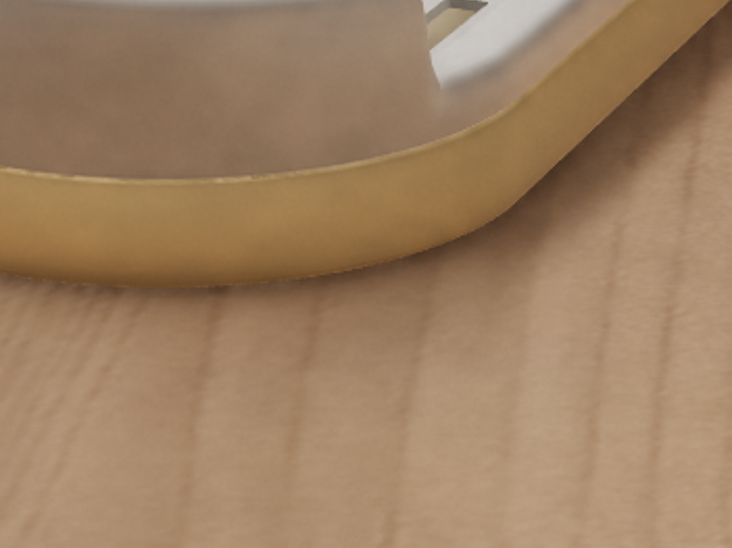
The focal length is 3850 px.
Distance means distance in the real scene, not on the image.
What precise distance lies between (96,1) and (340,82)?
0.021 m

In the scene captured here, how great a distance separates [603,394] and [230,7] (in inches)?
1.69

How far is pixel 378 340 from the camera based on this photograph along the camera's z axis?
30.3 centimetres

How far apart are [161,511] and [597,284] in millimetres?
54

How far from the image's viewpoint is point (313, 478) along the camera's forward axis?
0.280 m

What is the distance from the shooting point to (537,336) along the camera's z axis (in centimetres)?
30.4

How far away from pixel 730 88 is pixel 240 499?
0.098 m

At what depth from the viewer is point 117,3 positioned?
0.993ft

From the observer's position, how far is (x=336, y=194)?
31.3 cm

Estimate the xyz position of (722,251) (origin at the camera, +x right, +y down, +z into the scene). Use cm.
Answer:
(3.0, -0.2, 32.1)

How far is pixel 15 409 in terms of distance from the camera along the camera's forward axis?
0.290 m

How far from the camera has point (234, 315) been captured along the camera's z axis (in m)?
0.307

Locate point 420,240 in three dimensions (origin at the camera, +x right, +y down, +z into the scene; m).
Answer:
(0.004, -0.003, 0.319)

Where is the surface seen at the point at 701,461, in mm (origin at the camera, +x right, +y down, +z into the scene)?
(25, 14, 283)

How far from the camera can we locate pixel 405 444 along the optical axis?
285 millimetres

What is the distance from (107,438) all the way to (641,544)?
0.137 feet

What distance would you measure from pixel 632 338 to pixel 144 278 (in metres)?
0.040

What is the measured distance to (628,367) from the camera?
299 millimetres
